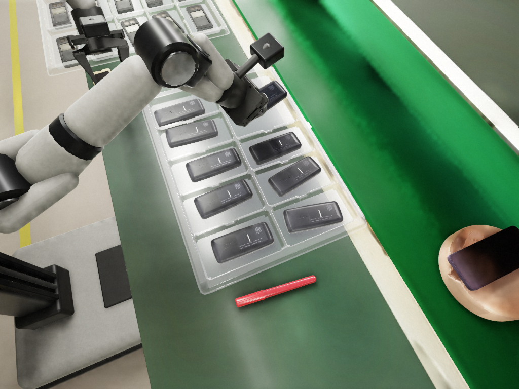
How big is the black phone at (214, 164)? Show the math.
Physical size: about 10.9 cm
Opposite edges: (188, 173), (239, 156)
Size in pixels = sqrt((239 - 188)^2 + (173 - 156)^2) = 54 px
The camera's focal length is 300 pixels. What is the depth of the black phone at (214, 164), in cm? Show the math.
Depth = focal length * physical size / size in pixels = 300 * 10.9 / 54 = 60.6 cm
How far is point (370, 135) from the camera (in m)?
0.68
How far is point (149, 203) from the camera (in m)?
0.57
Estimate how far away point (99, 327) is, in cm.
94.7
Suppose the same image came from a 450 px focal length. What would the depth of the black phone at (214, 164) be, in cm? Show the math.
Depth = focal length * physical size / size in pixels = 450 * 10.9 / 54 = 90.8 cm
